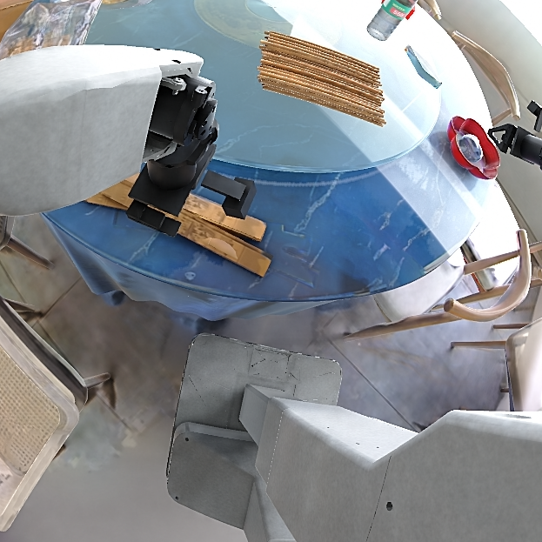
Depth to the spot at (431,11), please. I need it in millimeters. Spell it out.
one thousand fifty-one millimetres
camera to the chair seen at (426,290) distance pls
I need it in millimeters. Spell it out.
nine hundred sixty-one millimetres
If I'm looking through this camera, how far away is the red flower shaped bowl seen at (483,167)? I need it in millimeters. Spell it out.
six hundred ninety-four millimetres
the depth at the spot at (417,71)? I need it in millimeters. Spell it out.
six hundred seventy-seven millimetres
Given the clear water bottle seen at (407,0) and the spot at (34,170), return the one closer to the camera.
the spot at (34,170)
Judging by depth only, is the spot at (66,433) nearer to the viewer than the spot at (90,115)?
no
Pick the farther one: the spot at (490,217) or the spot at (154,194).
the spot at (490,217)
